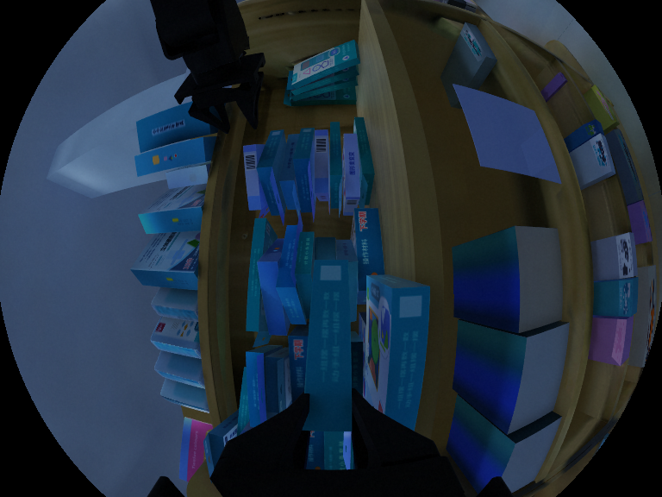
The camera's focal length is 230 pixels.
Find the distance between pixel (373, 291) and the camera. Answer in inches.
Approx. 8.0 inches
Report the depth value at the slim teal box at (264, 229). Answer in inches.
Approx. 13.4 inches
Depth of pixel (227, 59) from the viewer? Answer in inches.
Approx. 6.2 inches
Estimate the distance between the camera and pixel (328, 462). Answer in inches.
Approx. 9.0 inches
Okay, pixel (464, 305) versus pixel (322, 438): which one's closer to the camera?
Pixel (322, 438)
For this image, is pixel (252, 303) less than 30 inches away from the camera? Answer yes or no.
Yes
How far back from the lens is pixel (470, 405)? Answer in inches.
Approx. 10.7 inches
